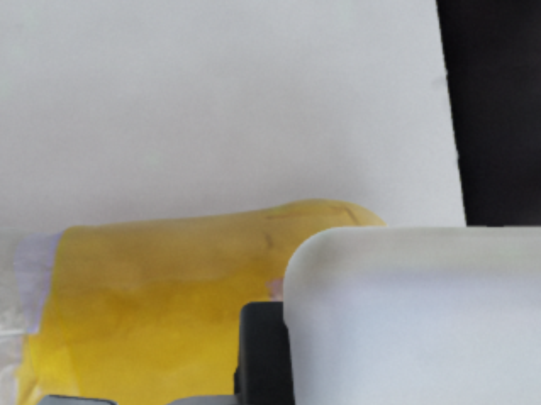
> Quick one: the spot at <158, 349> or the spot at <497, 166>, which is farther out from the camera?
The spot at <497, 166> is deeper.
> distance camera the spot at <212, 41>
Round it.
26cm from the camera.
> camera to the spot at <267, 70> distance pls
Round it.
It's 26cm away.
